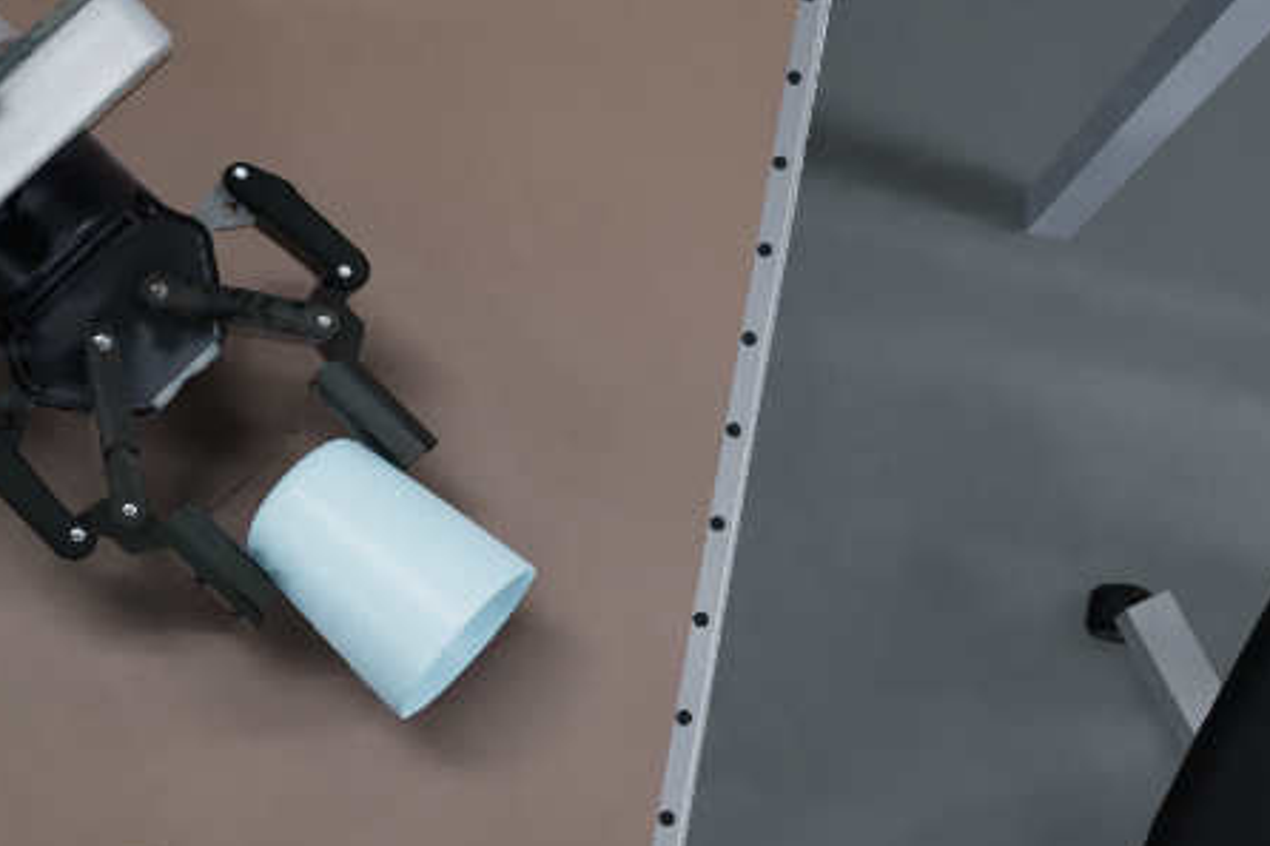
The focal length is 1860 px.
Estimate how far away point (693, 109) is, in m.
0.769
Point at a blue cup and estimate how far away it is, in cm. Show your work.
Position in the image: (371, 599)
Endpoints: (317, 629), (443, 503)
Span in the image = √((443 − 317)² + (629 − 503)²) = 178 px
Real span ≈ 6.2 cm
Depth = focal length × real span ÷ span in the image = 1860 × 6.2 ÷ 178 = 64.8 cm
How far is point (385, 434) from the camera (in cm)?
66.3
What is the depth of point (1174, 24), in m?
1.330
